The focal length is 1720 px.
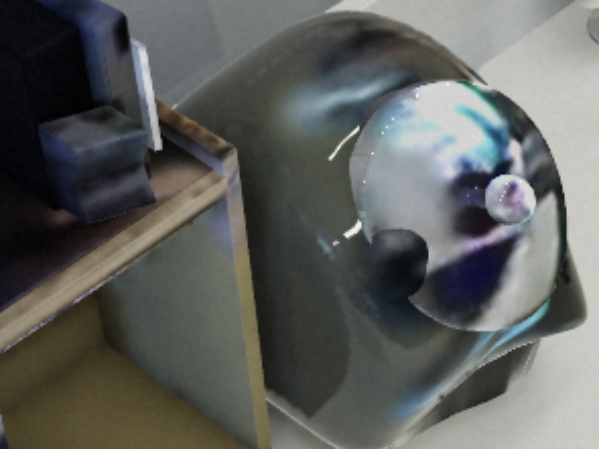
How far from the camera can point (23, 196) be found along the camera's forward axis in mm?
748

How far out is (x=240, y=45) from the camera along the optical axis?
958 millimetres

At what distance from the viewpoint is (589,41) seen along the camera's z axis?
113.3 centimetres

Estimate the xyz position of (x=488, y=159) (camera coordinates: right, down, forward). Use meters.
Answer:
(0.087, -0.030, 0.789)

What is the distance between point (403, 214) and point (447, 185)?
2.4 cm

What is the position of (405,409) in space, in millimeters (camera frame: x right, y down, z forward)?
(50, 88, 818)

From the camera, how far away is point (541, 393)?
35.70 inches

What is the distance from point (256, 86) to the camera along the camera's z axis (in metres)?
0.82

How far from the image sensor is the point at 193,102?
842mm

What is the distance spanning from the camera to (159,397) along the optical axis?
915 mm

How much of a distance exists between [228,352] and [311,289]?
0.07 metres

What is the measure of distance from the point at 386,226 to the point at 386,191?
1.6 centimetres

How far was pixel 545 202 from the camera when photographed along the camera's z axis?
813mm

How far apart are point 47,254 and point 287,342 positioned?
159mm

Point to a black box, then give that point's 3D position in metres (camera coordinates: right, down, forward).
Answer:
(86,122), at (-0.086, -0.041, 0.705)
